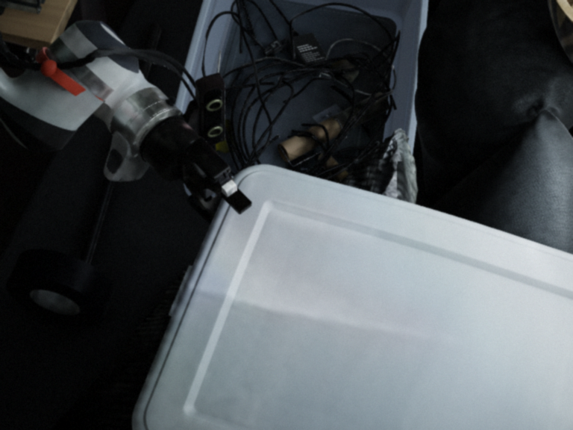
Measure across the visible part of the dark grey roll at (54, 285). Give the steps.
Physical size ≈ 15.1 cm
Opposite edges: (12, 269), (108, 306)
Size in pixels = √((108 − 12)² + (306 − 269)²) = 103 px
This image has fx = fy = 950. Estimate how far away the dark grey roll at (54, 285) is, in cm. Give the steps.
Depth = focal length × physical size ÷ size in pixels = 950 × 15.1 ÷ 103 = 139.3 cm
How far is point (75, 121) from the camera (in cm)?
119.5
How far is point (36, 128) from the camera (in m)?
1.168
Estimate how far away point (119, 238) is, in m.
1.599
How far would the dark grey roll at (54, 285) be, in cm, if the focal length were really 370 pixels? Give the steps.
Depth = focal length × physical size ÷ size in pixels = 370 × 15.1 ÷ 103 = 54.2 cm
